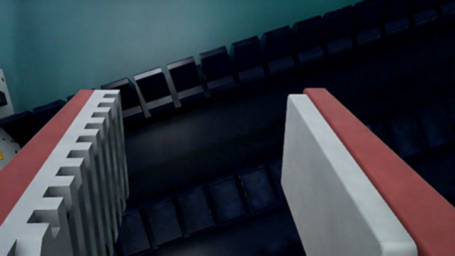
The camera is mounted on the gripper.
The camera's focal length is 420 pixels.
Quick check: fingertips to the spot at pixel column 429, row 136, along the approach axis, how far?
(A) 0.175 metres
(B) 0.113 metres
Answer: B
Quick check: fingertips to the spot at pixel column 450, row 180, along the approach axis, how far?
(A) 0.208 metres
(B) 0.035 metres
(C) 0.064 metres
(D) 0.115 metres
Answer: D
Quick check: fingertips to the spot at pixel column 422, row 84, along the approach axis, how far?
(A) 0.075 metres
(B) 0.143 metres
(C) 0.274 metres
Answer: B
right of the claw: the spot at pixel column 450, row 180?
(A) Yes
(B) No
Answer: A
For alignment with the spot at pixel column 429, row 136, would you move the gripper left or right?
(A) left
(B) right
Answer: B
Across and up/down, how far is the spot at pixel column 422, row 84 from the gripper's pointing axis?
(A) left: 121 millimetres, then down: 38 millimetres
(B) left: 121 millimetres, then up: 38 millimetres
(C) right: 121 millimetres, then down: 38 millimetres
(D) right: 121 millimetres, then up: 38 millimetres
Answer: C
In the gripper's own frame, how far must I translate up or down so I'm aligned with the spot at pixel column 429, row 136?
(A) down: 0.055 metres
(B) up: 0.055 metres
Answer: A
